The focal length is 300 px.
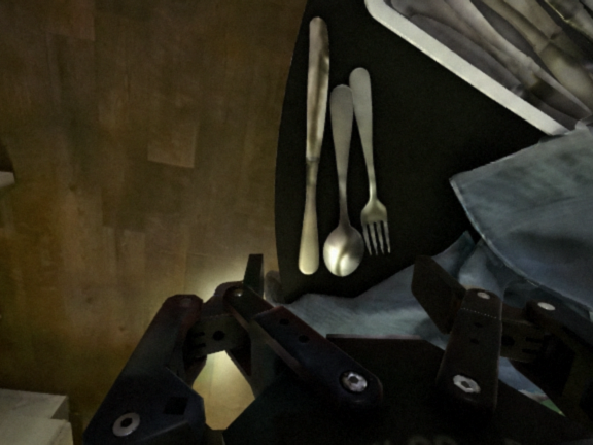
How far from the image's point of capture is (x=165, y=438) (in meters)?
0.060

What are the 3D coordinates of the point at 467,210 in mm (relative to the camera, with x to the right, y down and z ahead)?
(146, -10, 269)

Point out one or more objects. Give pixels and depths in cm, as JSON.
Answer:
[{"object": "silver utensil", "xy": [579, 78], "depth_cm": 25.4}, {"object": "white cutlery tray", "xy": [412, 32], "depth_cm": 19.7}, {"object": "spoon", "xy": [340, 243], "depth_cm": 27.9}]

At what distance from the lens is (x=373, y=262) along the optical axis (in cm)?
31.2

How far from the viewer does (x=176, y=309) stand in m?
0.101

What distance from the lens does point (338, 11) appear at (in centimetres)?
22.8

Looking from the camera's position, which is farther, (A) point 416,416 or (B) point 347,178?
(B) point 347,178

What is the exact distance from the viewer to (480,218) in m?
0.270

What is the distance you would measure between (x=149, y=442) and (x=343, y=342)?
0.057 m

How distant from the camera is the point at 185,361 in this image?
0.109 m

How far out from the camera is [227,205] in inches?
40.87

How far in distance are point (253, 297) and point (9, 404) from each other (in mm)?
1823

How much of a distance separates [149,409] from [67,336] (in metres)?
1.520

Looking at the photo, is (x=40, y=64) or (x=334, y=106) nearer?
(x=334, y=106)

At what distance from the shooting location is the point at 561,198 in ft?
0.832

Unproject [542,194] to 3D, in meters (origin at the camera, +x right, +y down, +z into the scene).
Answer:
(0.197, -0.023, 0.256)

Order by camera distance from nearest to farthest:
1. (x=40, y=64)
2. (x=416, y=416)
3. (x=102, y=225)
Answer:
(x=416, y=416) → (x=40, y=64) → (x=102, y=225)

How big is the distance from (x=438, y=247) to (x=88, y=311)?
4.379 ft
